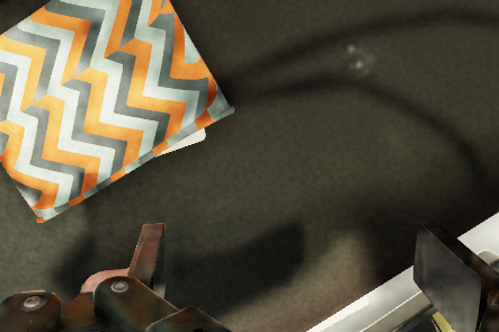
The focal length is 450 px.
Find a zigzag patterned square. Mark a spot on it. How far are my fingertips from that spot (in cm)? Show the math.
Where the fingertips would meet: at (284, 235), depth ≈ 16.9 cm
Zigzag patterned square: at (52, 88), depth ≈ 19.2 cm
Ahead = object depth - fingertip depth = 19.2 - 16.9 = 2.3 cm
Right of the fingertips ≈ -9.5 cm
Down from the fingertips ≈ -5.8 cm
Total distance = sqrt(ahead^2 + right^2 + down^2) = sqrt(2.3^2 + (-9.5)^2 + (-5.8)^2) = 11.4 cm
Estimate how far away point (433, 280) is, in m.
0.144
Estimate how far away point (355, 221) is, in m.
0.211
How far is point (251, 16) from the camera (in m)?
0.196
